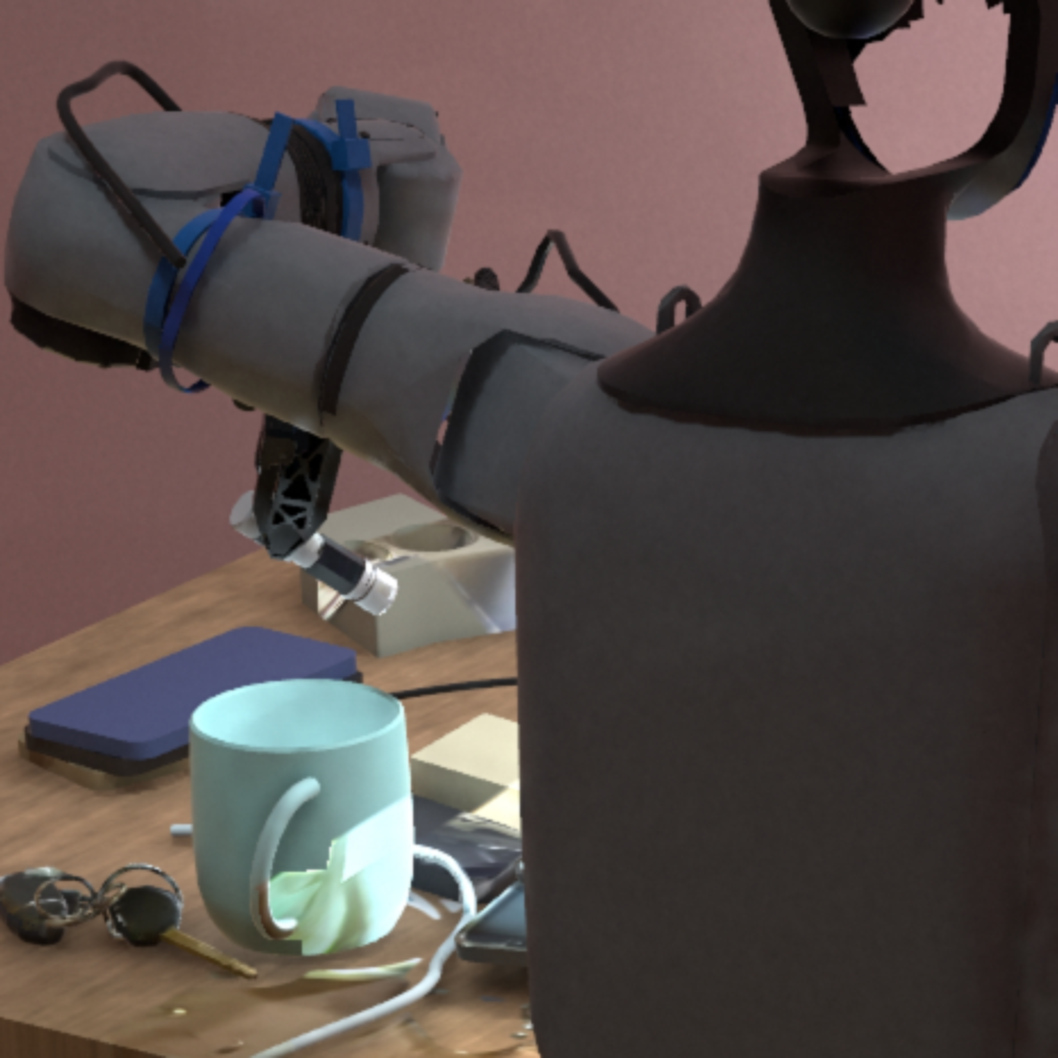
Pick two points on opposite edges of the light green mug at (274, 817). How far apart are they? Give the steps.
Physical span ≈ 8.6 cm
Edge pixels: (191, 820), (412, 814)
Span in pixels = √((412 - 191)² + (820 - 814)²) = 221 px
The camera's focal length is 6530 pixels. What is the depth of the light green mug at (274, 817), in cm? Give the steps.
Depth = focal length · physical span / span in pixels = 6530 · 8.6 / 221 = 254.1 cm
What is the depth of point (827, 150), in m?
2.075
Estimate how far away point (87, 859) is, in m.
2.663
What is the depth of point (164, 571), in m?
3.298
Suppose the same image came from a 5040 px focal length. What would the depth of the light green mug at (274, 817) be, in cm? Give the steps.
Depth = focal length · physical span / span in pixels = 5040 · 8.6 / 221 = 196.1 cm
